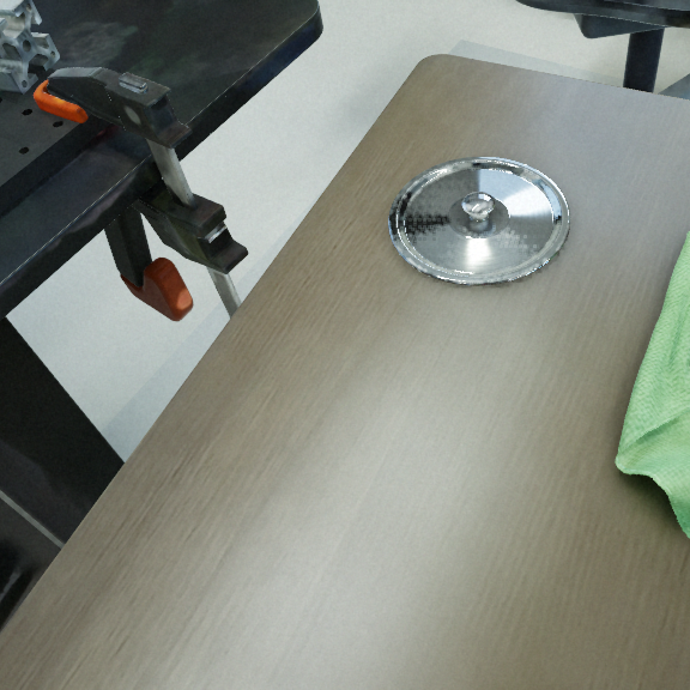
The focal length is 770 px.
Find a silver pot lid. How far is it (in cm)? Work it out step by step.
Pixel: (486, 201)
Edge pixels: (388, 221), (570, 221)
Size in pixels = 570 - 388 = 182 px
Actual size ~ 9.7 cm
Depth = focal length * actual size / size in pixels = 770 * 9.7 / 182 = 41.0 cm
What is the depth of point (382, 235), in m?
0.414
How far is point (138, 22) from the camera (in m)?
0.517
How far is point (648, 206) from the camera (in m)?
0.416
